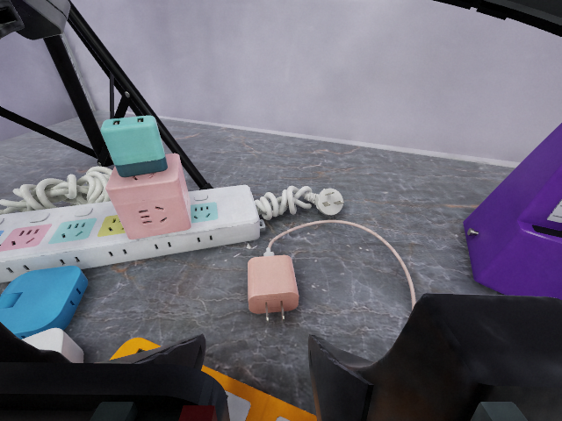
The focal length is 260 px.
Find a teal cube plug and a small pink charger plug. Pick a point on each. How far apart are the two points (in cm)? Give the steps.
Teal cube plug: at (128, 152), depth ≈ 21.7 cm
Small pink charger plug: at (276, 281), depth ≈ 21.9 cm
Difference across the image ≈ 16.5 cm
Depth difference = 21.9 - 21.7 = 0.2 cm
Straight-line distance = √(difference across the image² + depth difference²) = √(16.5² + 0.2²) = 16.5 cm
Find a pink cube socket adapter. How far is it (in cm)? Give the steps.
Location: (147, 205)
Opposite edges: (114, 207), (187, 189)
Size in pixels = √((187 - 114)² + (207 - 189)²) = 75 px
Actual size ≈ 7.0 cm
Distance = focal length × actual size / size in pixels = 260 × 7.0 / 75 = 24.3 cm
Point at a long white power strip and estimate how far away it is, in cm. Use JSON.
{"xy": [80, 237], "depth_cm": 25.5}
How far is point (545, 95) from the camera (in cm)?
41.7
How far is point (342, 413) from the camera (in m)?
0.071
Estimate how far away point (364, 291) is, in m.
0.244
